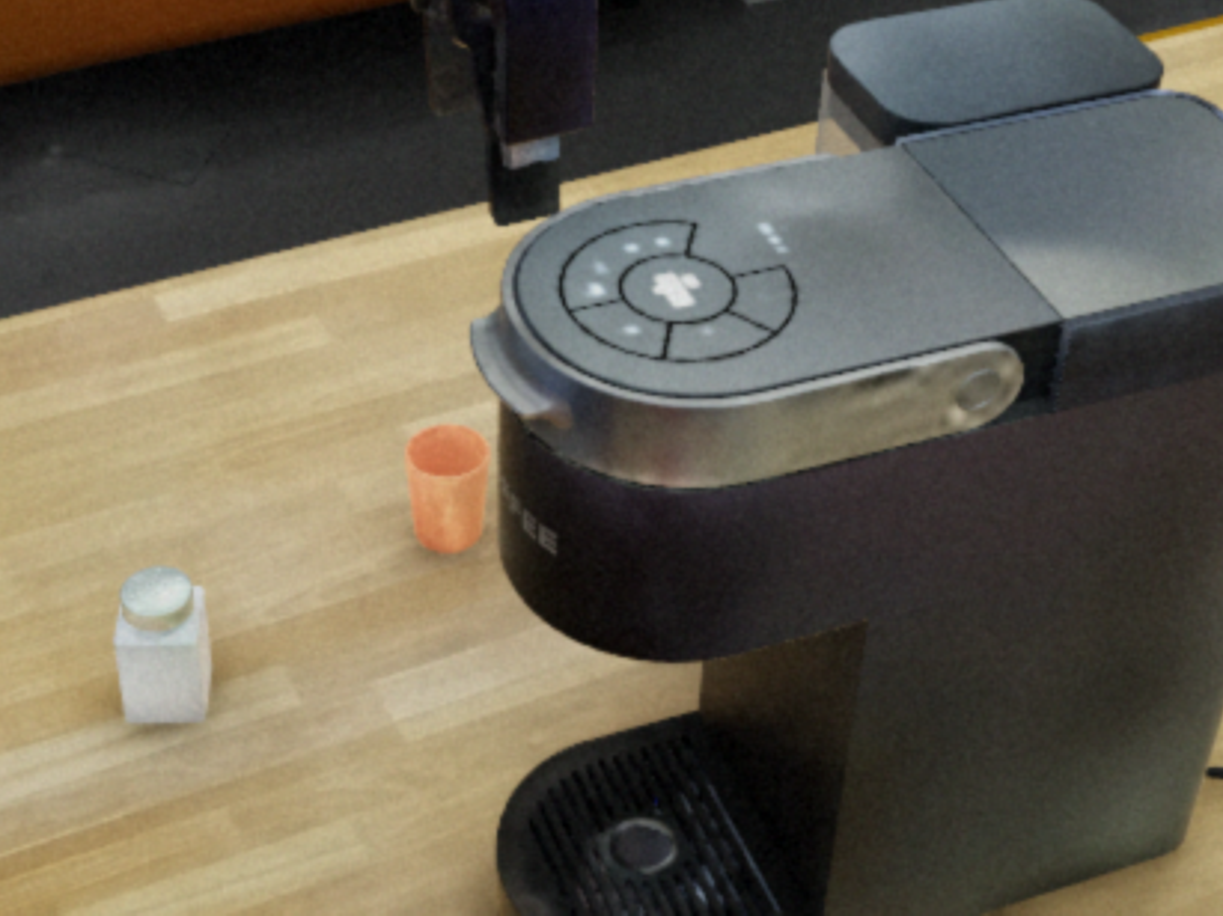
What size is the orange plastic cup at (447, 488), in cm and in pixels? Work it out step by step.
Real span ≈ 6.1 cm
Endpoints: (447, 426), (447, 552)
Span in pixels = 552 - 426 = 126 px
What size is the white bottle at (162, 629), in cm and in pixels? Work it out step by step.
Real span ≈ 7.2 cm
Endpoints: (162, 565), (162, 722)
Span in pixels = 722 - 565 = 157 px
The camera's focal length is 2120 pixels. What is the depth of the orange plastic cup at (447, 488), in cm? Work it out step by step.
Distance from the camera = focal length * real span / span in pixels = 2120 * 6.1 / 126 = 102.6 cm
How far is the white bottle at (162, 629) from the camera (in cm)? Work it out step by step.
Distance from the camera = focal length * real span / span in pixels = 2120 * 7.2 / 157 = 97.2 cm
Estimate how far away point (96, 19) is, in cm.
242.7
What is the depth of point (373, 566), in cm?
101.8
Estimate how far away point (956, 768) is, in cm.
79.5
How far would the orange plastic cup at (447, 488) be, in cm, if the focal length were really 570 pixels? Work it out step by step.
Distance from the camera = focal length * real span / span in pixels = 570 * 6.1 / 126 = 27.6 cm
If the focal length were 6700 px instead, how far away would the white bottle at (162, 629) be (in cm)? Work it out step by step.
Distance from the camera = focal length * real span / span in pixels = 6700 * 7.2 / 157 = 307.3 cm
